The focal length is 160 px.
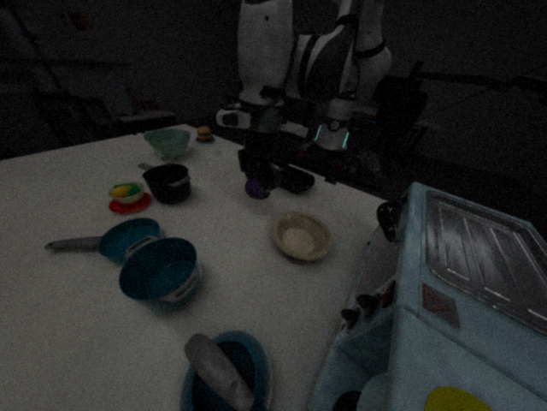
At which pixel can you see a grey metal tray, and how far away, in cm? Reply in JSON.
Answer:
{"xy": [515, 253], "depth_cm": 23.5}

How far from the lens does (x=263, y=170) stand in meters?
0.396

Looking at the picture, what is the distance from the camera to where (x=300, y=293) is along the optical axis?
0.350 meters

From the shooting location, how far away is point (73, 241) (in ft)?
1.158

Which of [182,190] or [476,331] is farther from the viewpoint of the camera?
[182,190]

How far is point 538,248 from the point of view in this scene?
0.772 ft

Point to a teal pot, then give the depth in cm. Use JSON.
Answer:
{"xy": [164, 289], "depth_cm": 32.5}

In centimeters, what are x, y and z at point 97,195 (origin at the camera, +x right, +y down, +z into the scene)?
(-52.8, -3.0, 49.6)

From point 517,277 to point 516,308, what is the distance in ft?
0.181

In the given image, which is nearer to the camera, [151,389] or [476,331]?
[476,331]

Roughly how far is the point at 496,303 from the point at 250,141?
0.396 m

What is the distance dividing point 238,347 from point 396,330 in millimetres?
246

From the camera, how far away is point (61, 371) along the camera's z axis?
233 mm

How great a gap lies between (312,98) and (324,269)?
1.231ft

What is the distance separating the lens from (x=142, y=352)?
25.6 cm

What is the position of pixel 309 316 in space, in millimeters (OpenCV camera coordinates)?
(70, 214, 320)

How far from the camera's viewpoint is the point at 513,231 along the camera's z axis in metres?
0.273

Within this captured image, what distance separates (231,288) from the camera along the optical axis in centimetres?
34.2

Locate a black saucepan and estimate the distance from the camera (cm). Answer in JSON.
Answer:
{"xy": [161, 180], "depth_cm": 53.1}

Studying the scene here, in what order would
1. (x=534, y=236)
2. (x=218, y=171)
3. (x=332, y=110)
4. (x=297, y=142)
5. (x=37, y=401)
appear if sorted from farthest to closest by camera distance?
1. (x=297, y=142)
2. (x=332, y=110)
3. (x=218, y=171)
4. (x=534, y=236)
5. (x=37, y=401)

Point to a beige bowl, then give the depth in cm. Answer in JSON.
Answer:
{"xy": [300, 234], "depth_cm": 47.1}

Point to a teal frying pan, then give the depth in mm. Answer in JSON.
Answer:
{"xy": [114, 239], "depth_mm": 393}

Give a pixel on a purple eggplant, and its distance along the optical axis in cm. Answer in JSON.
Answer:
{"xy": [252, 187], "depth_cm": 42.2}
